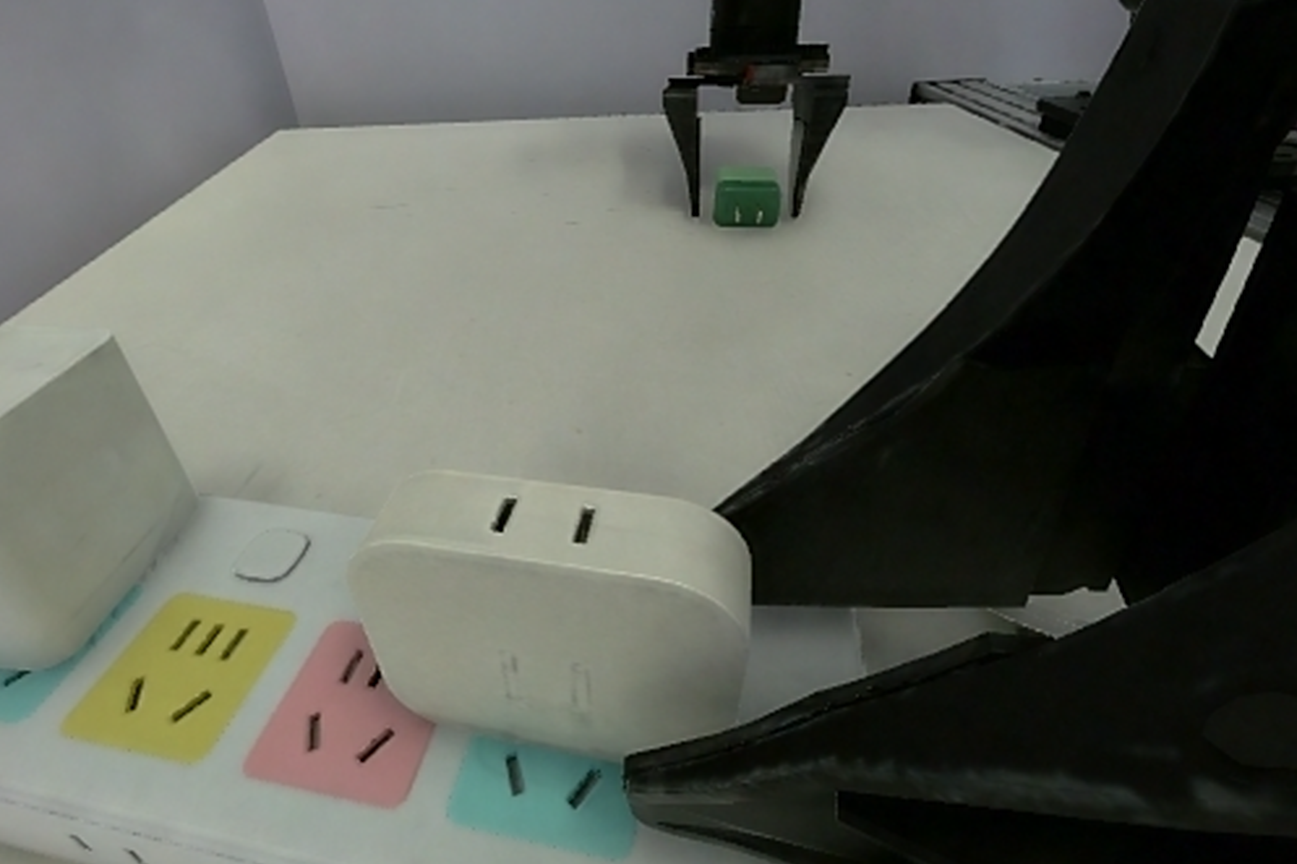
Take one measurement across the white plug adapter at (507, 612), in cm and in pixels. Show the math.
Real span ≈ 6.4 cm
Endpoints: (349, 593), (748, 643)
Span in pixels = sqrt((748 - 349)^2 + (643 - 593)^2) = 402 px
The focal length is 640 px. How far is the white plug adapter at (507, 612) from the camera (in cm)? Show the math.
Depth = focal length * real span / span in pixels = 640 * 6.4 / 402 = 10.2 cm
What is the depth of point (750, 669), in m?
0.137
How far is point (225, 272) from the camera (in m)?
0.380
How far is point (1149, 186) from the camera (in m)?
0.079
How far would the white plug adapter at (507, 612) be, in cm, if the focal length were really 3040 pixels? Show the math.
Depth = focal length * real span / span in pixels = 3040 * 6.4 / 402 = 48.4 cm
